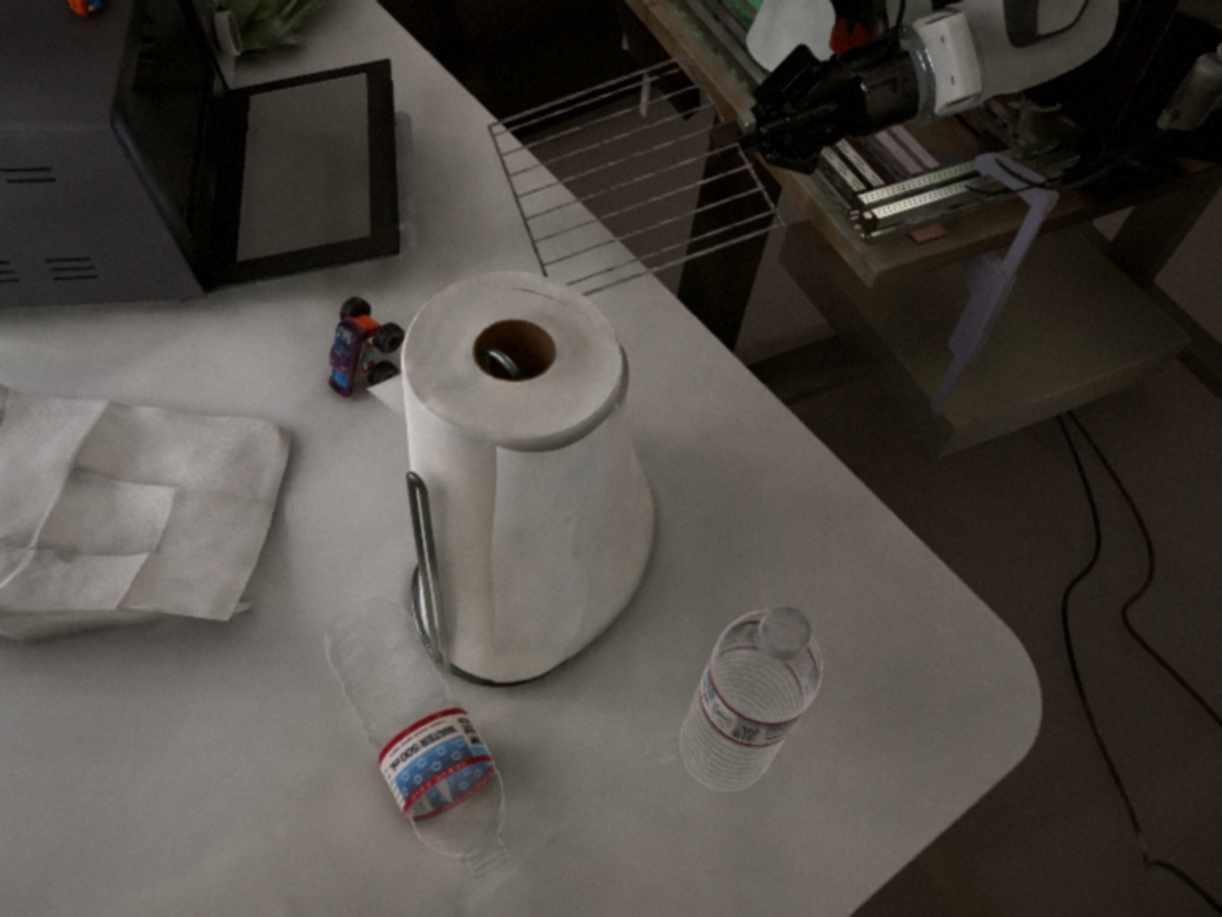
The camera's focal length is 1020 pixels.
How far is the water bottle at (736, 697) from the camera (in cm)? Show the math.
Real size: about 6.2 cm
Opposite edges: (702, 678), (793, 730)
Apparent size = sqrt((793 - 702)^2 + (730 - 678)^2) = 105 px
Distance from the camera = focal length * real size / apparent size = 1020 * 6.2 / 105 = 60.2 cm
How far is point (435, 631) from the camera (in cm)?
69.0
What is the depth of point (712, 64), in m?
1.17
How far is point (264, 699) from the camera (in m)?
0.70
